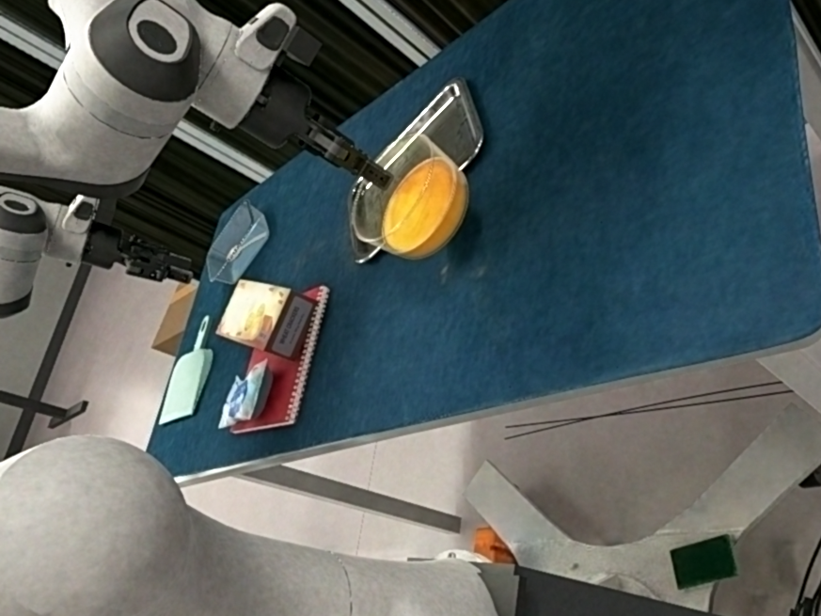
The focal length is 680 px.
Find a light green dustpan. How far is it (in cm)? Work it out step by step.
Pixel: (183, 377)
Edge pixels: (172, 420), (212, 317)
Span in the image = sqrt((212 - 172)^2 + (420 - 317)^2) = 110 px
True span: about 20.3 cm
Depth = focal length * true span / span in the image = 680 * 20.3 / 110 = 125.5 cm
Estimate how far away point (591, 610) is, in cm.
63.6
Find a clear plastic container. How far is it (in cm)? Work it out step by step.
Pixel: (238, 229)
Edge pixels: (212, 281), (260, 212)
Span in the image = sqrt((260 - 212)^2 + (281 - 212)^2) = 84 px
True span: about 15.7 cm
Depth = focal length * true span / span in the image = 680 * 15.7 / 84 = 127.1 cm
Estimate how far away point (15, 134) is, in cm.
56.9
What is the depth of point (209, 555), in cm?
39.0
